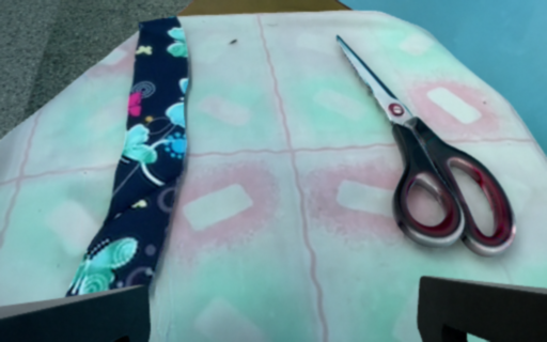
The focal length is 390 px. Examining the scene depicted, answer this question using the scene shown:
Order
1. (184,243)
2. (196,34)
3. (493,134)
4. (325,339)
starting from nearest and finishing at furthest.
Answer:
1. (325,339)
2. (184,243)
3. (493,134)
4. (196,34)

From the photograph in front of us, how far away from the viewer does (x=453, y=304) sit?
3.27 inches

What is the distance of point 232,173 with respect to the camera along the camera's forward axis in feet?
0.823

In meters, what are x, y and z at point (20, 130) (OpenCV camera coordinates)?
(-0.170, -0.027, 0.265)

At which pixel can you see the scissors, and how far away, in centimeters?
(427, 162), 24.8 centimeters

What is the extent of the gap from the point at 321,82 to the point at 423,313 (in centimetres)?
23.0

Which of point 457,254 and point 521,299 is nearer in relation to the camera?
point 521,299

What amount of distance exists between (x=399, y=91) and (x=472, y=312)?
25.0 cm

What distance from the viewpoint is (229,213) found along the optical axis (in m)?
0.234

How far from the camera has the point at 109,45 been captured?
5.375 feet

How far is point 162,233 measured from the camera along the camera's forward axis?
0.724ft

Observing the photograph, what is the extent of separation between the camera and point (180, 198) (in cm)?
23.9

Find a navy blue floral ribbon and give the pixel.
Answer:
(151, 159)

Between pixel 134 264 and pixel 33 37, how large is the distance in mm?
1817

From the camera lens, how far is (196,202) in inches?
9.34

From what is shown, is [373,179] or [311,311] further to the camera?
[373,179]

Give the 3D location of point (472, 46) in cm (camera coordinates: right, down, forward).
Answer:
(19.3, -12.1, 38.1)

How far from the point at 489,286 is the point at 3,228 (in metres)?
0.245

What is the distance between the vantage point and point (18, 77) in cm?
150.5
